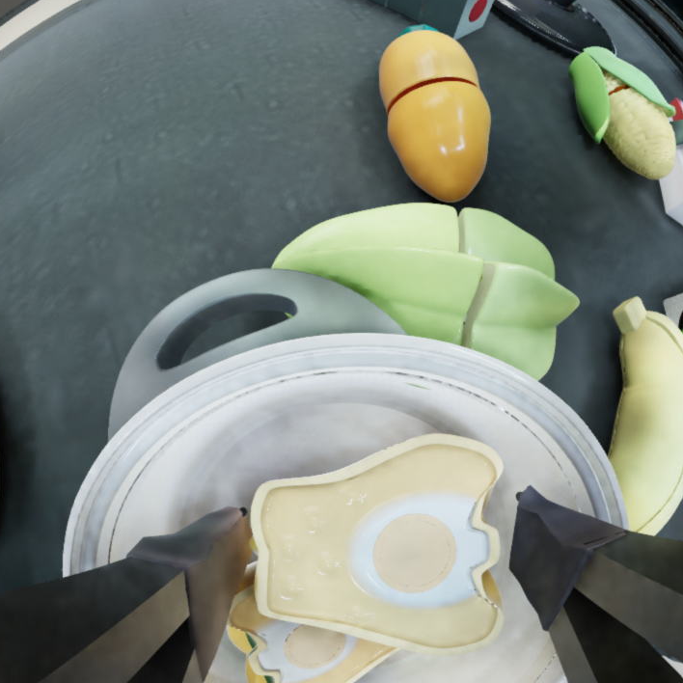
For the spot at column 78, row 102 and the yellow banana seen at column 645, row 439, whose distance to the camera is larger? spot at column 78, row 102
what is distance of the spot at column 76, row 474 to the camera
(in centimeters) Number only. 9.9
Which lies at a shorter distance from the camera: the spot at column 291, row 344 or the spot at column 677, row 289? spot at column 291, row 344
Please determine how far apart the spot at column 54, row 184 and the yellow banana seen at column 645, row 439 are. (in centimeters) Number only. 24.8
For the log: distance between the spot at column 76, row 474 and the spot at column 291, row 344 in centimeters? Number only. 10.7
